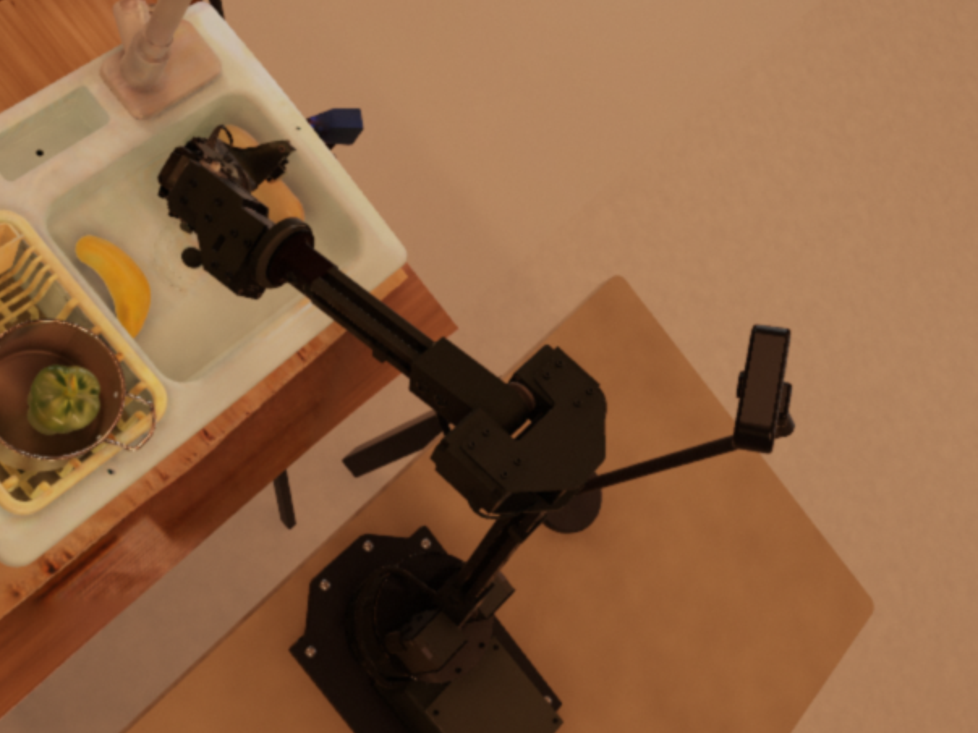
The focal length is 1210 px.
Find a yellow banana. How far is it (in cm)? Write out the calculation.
Position in the image: (138, 300)
Edges: (92, 236), (145, 319)
Size in the image = √((145 - 92)² + (319 - 236)²) = 98 px
Real size ≈ 7.4 cm
Depth = focal length · real size / size in the image = 1210 · 7.4 / 98 = 91.4 cm
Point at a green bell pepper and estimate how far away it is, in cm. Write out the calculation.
Position in the image: (80, 403)
Edges: (27, 399), (98, 399)
Size in the image = 98 - 27 = 71 px
Real size ≈ 4.7 cm
Depth = focal length · real size / size in the image = 1210 · 4.7 / 71 = 80.1 cm
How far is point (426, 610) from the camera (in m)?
0.932
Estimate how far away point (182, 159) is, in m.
0.810
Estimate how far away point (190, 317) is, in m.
0.944
